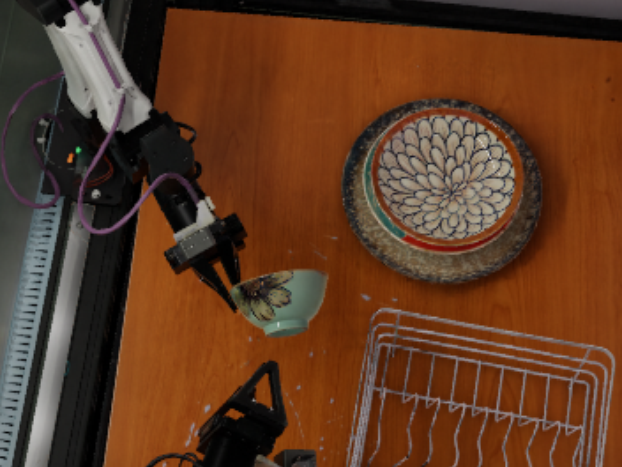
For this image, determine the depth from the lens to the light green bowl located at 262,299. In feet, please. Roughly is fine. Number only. 6
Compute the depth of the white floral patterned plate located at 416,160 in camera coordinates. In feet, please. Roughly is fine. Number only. 7
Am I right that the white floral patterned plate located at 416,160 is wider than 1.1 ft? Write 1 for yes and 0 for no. 0
